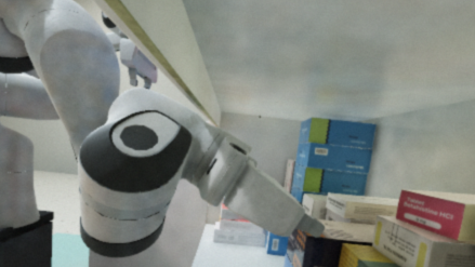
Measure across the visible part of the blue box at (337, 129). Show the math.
Physical size ≈ 6.3 cm
Opposite edges: (336, 145), (338, 120)
Apparent size = √((338 − 336)² + (145 − 120)²) = 25 px
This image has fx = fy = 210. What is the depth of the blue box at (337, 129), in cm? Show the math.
Distance from the camera = focal length × physical size / apparent size = 210 × 6.3 / 25 = 52.9 cm
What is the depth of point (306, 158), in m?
0.549
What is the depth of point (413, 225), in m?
0.232
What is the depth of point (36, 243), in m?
0.596
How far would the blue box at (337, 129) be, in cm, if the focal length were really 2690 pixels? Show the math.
Distance from the camera = focal length × physical size / apparent size = 2690 × 6.3 / 25 = 677.9 cm
